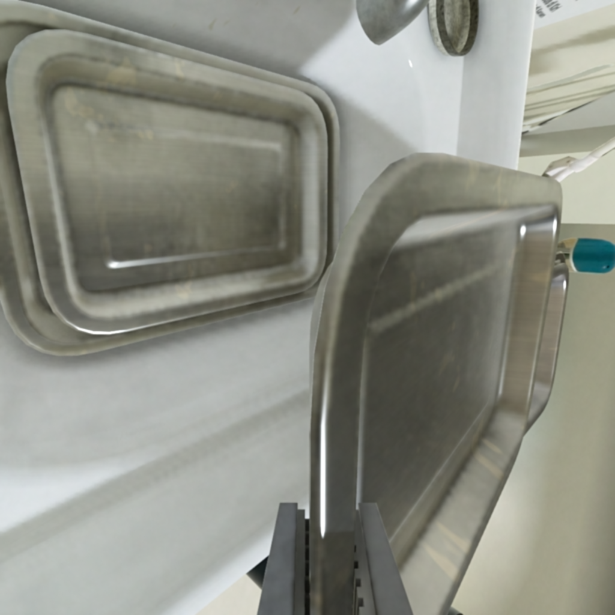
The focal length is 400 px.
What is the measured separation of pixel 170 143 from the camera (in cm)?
29.9

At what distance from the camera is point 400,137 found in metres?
0.41

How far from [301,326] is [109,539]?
234mm

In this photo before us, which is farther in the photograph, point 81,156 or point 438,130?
point 438,130

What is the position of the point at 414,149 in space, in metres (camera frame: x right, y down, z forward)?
(0.111, -0.164, 0.412)

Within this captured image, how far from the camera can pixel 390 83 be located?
382mm

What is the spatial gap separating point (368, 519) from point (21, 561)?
19.0cm

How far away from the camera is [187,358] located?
31.1 centimetres

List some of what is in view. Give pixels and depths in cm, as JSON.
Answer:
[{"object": "silver tray", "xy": [451, 379], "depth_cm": 18.4}]

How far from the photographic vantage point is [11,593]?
0.590 feet

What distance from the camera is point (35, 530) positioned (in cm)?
19.6

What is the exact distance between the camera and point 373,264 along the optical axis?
0.07 metres

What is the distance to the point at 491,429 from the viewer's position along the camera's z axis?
0.903 ft

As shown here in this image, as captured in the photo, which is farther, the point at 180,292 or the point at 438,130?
the point at 438,130

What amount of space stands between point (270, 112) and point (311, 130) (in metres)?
0.05

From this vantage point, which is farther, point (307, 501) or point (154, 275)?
point (154, 275)

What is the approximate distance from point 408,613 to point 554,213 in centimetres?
23.4

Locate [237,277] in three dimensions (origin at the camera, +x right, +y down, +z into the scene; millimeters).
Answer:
(-65, -28, 365)
